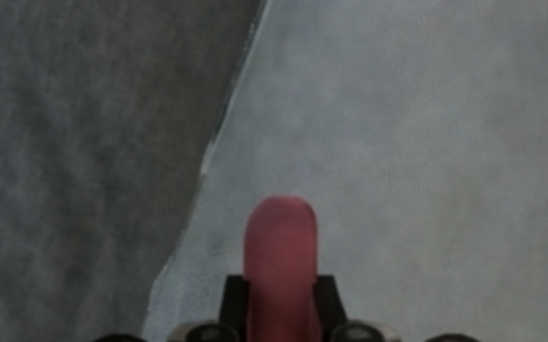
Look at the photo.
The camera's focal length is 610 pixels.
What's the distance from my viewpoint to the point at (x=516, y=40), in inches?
11 inches
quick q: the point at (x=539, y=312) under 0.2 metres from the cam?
no
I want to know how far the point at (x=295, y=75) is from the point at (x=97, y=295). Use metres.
0.31 metres
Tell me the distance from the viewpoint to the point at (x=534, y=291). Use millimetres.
307 millimetres
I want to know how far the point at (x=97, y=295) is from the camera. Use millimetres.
521 millimetres
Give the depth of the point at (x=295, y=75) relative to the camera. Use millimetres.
312 millimetres
